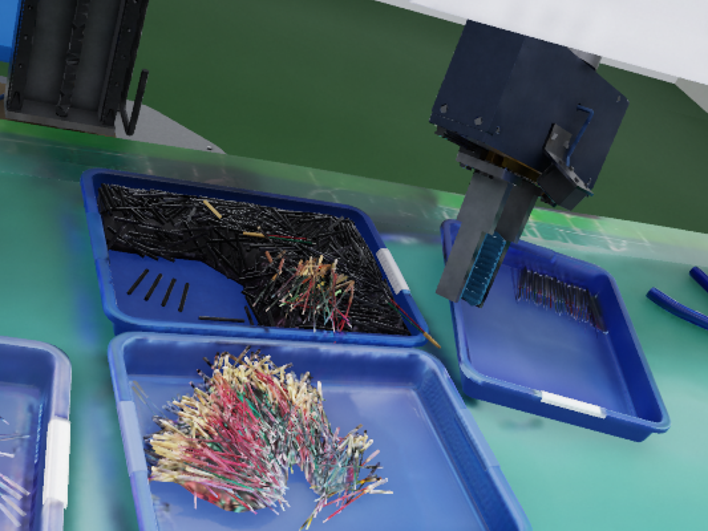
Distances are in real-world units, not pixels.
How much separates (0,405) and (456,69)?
12.26 inches

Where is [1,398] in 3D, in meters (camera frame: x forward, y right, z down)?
(0.493, -0.181, 0.070)

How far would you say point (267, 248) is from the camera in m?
0.653

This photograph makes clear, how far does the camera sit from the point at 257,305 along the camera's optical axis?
0.624 metres

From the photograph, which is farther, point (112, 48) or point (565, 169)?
point (112, 48)

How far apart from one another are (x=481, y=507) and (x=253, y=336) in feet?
0.571

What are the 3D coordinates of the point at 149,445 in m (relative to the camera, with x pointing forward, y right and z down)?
(0.499, -0.109, 0.097)

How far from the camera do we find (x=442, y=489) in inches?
21.47

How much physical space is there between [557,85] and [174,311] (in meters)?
0.278

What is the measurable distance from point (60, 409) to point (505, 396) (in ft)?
0.977

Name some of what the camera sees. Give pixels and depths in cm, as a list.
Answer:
- blue tray [509, 368]: 67.7 cm

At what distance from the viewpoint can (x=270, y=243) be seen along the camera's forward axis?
664mm

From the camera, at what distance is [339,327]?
0.614m

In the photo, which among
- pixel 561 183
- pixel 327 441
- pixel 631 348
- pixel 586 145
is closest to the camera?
pixel 327 441

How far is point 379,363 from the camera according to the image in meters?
0.603

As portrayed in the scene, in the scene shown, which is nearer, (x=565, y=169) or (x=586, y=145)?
(x=565, y=169)

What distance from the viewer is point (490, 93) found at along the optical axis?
1.748ft

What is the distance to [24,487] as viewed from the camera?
45.2 centimetres
